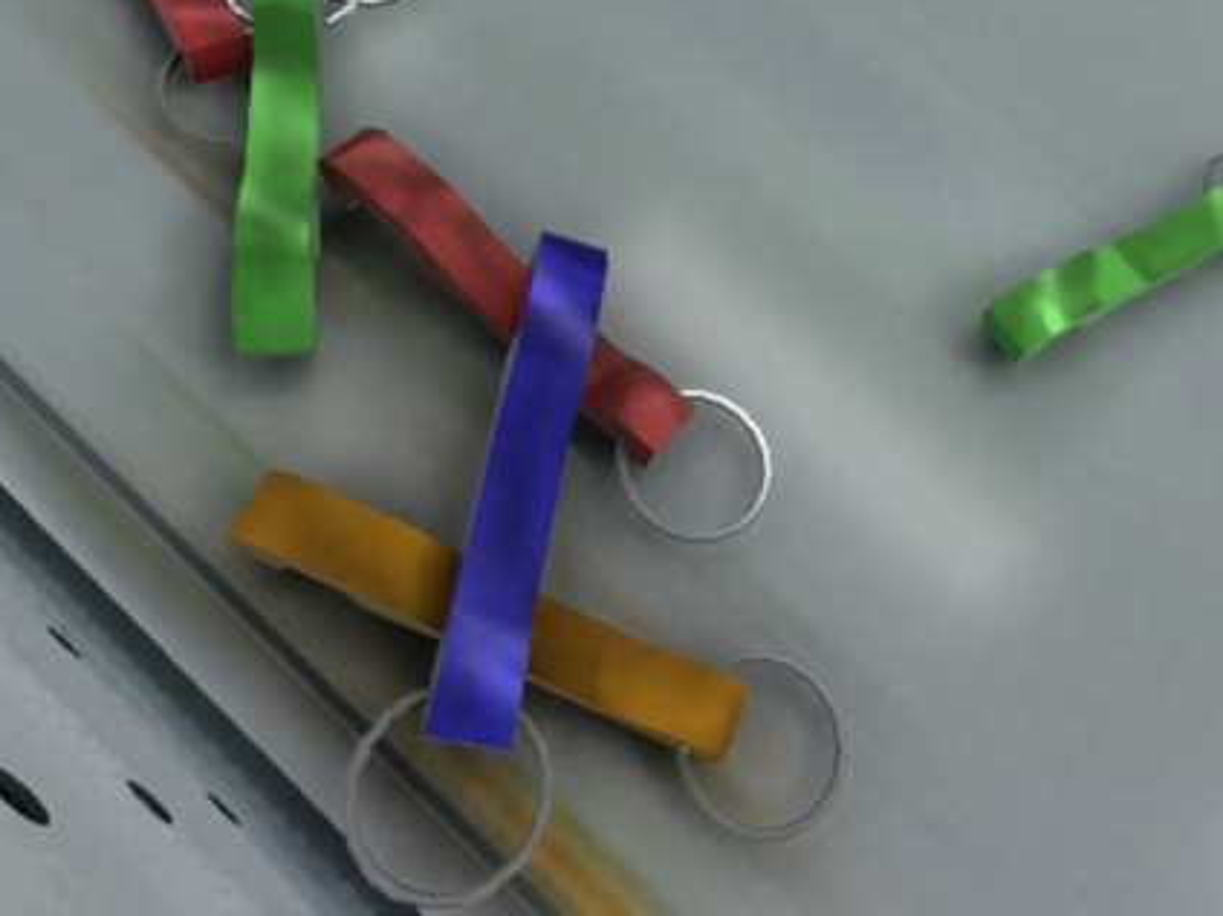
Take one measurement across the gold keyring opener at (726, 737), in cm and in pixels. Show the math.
Real size ~ 3.5 cm
Opposite edges: (558, 695), (843, 766)
Size in the image = sqrt((843 - 558)**2 + (766 - 695)**2) = 294 px
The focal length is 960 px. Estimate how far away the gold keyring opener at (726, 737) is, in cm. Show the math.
Depth = focal length * real size / size in the image = 960 * 3.5 / 294 = 11.4 cm
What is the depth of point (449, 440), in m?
0.12
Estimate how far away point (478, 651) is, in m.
0.10
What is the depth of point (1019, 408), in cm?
14.4
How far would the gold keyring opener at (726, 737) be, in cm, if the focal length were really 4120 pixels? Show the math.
Depth = focal length * real size / size in the image = 4120 * 3.5 / 294 = 49.0 cm
